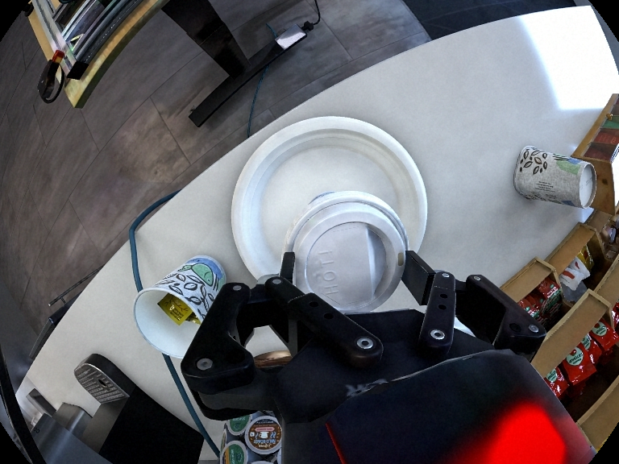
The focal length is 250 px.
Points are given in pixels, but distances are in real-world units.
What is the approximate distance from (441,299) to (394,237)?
2.51 inches

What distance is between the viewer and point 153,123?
1011 mm

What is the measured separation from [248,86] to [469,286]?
46.18 inches

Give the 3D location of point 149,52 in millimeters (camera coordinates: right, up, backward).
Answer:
(-842, 944, -885)

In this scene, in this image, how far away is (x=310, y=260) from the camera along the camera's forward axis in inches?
6.08

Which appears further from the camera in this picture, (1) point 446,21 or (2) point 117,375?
(1) point 446,21

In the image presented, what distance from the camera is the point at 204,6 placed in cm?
38.0

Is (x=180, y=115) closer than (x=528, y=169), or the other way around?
(x=528, y=169)

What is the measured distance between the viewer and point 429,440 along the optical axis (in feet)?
0.08

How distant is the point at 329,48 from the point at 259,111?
1.469ft

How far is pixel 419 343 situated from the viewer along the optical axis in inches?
2.86

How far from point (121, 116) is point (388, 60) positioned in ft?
4.60

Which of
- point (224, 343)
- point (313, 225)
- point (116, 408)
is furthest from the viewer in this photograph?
point (116, 408)

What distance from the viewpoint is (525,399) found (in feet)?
0.08

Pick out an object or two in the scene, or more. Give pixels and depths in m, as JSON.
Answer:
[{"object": "white sachet", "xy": [573, 278], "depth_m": 0.250}, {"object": "cable", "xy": [141, 217], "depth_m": 0.311}]

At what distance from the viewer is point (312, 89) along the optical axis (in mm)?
1000

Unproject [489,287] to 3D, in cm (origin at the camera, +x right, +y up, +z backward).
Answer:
(9.2, -2.9, -10.3)

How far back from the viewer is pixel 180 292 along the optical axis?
20.1 centimetres
